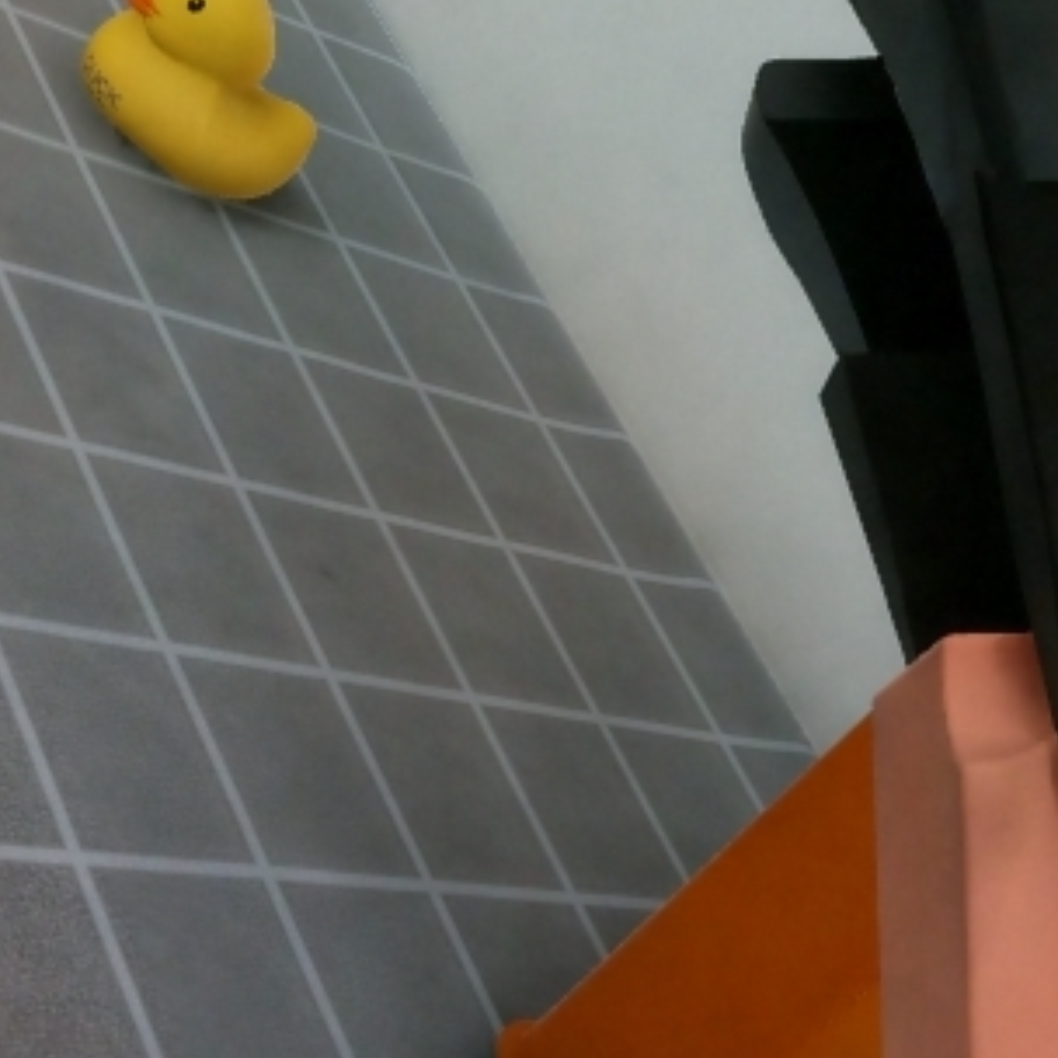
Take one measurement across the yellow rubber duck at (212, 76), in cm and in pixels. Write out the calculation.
Real span ≈ 3.8 cm
Opposite edges: (108, 116), (274, 53)
Apparent span = √((274 - 108)² + (116 - 53)²) = 178 px
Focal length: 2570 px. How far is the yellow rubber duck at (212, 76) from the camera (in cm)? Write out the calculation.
Distance from the camera = focal length · real span / apparent span = 2570 · 3.8 / 178 = 54.9 cm
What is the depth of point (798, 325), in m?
0.611
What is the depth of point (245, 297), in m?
0.550
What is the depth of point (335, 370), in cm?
55.4
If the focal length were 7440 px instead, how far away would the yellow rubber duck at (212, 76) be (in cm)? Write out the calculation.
Distance from the camera = focal length · real span / apparent span = 7440 · 3.8 / 178 = 158.8 cm
